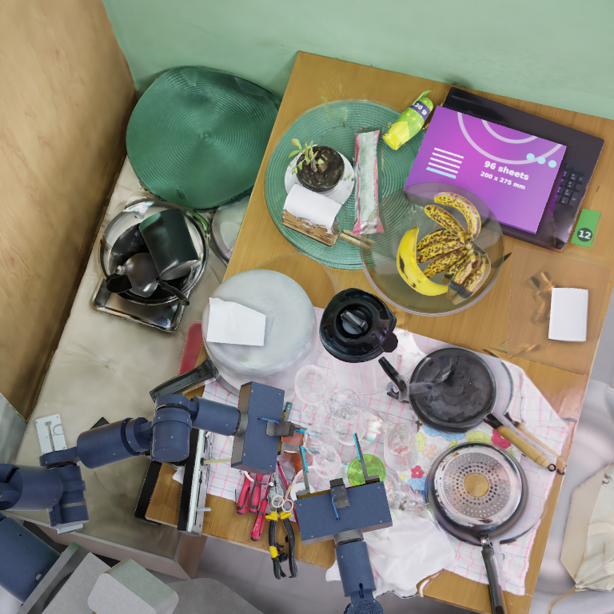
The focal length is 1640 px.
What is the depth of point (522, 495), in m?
3.189
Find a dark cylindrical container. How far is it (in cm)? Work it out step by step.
Pixel: (166, 229)
Endpoints: (158, 212), (181, 276)
Size in pixels = √((181 - 158)² + (276 - 212)²) = 68 px
Physical size ≈ 15.6 cm
Depth = focal length · physical size / size in pixels = 1640 · 15.6 / 68 = 376.2 cm
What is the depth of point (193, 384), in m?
3.306
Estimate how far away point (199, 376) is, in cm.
331.1
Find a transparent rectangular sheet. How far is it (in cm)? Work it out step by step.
Pixel: (528, 295)
Endpoints: (537, 361), (562, 256)
Size in pixels = √((562 - 537)² + (361 - 256)²) = 108 px
Physical size ≈ 23.1 cm
Depth = focal length · physical size / size in pixels = 1640 · 23.1 / 108 = 350.8 cm
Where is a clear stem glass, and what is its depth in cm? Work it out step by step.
Pixel: (316, 440)
Endpoints: (307, 451), (336, 448)
Size in pixels = √((336 - 307)² + (451 - 448)²) = 29 px
Physical size ≈ 5.4 cm
Depth = focal length · physical size / size in pixels = 1640 · 5.4 / 29 = 305.4 cm
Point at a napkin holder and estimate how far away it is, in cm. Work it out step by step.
Pixel: (308, 217)
Endpoints: (285, 201), (340, 228)
Size in pixels = √((340 - 285)² + (228 - 201)²) = 61 px
Physical size ≈ 12.8 cm
Depth = focal length · physical size / size in pixels = 1640 · 12.8 / 61 = 344.1 cm
